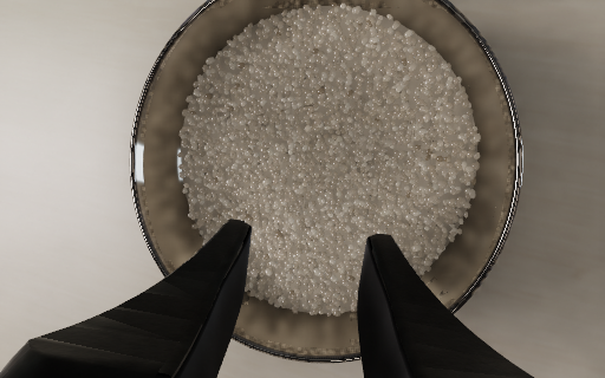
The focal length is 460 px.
> vertical distance from gripper axis to pixel [97, 265] (tool frame) in centimeters? Digits only. Use signs: + is down.
+8.7
> Tell me the end-effector-frame translation to pixel [541, 106]. I need it in centimeters. Digits only. Positive means left and down and forward.
-9.6, -1.3, +9.9
> I need the distance between the fingertips and pixel [590, 186]. I need it in centimeters. Digits only.
14.2
> How far must the end effector move forward until its tips are level with pixel [97, 265] in centimeters? Digits only.
9.8
> Do I correct left or right to get aligned with pixel [97, 265]?
left
